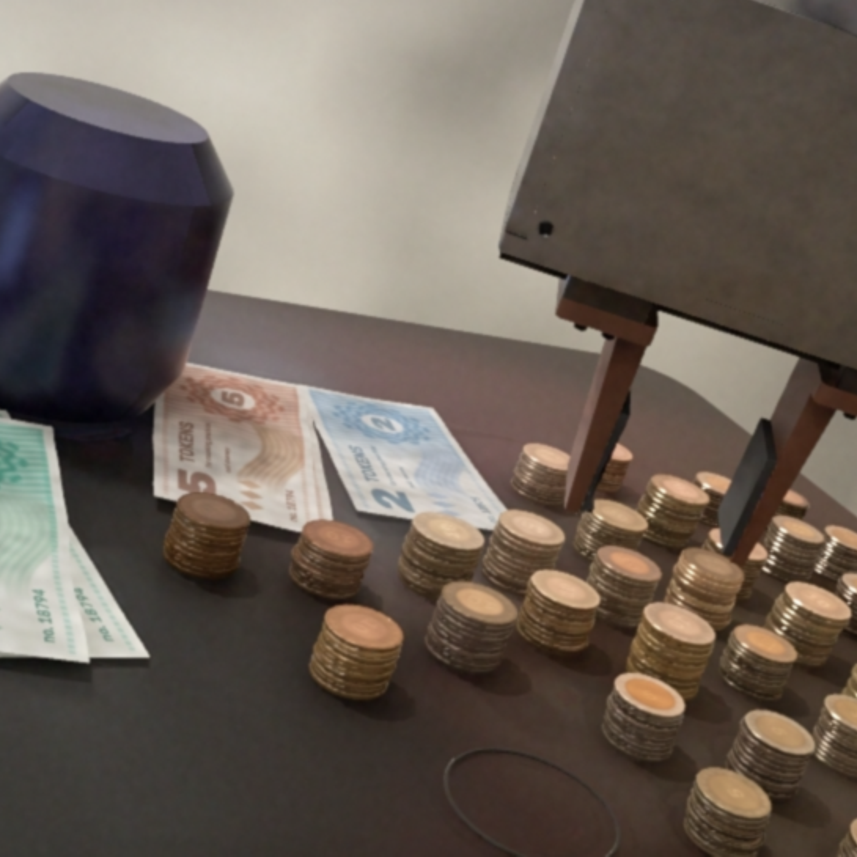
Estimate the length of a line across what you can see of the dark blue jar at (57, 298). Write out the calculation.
Real span ≈ 14.1 cm
Endpoints: (28, 415), (111, 86)
Span in pixels = √((111 − 28)² + (415 − 86)²) = 339 px
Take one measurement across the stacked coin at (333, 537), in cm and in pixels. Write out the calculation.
Real span ≈ 2.7 cm
Endpoints: (301, 527), (372, 550)
Span in pixels = √((372 − 301)² + (550 − 527)²) = 75 px
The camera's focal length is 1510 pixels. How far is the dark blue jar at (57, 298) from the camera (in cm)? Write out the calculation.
Depth = focal length × real span ÷ span in pixels = 1510 × 14.1 ÷ 339 = 62.8 cm
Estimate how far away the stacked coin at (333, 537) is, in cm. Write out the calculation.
Depth = focal length × real span ÷ span in pixels = 1510 × 2.7 ÷ 75 = 54.4 cm
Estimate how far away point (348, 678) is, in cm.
48.7
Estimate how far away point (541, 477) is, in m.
0.698
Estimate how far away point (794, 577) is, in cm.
71.3
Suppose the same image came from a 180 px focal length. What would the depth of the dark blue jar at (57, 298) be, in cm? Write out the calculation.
Depth = focal length × real span ÷ span in pixels = 180 × 14.1 ÷ 339 = 7.5 cm
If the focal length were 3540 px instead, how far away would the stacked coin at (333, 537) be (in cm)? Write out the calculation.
Depth = focal length × real span ÷ span in pixels = 3540 × 2.7 ÷ 75 = 127.4 cm
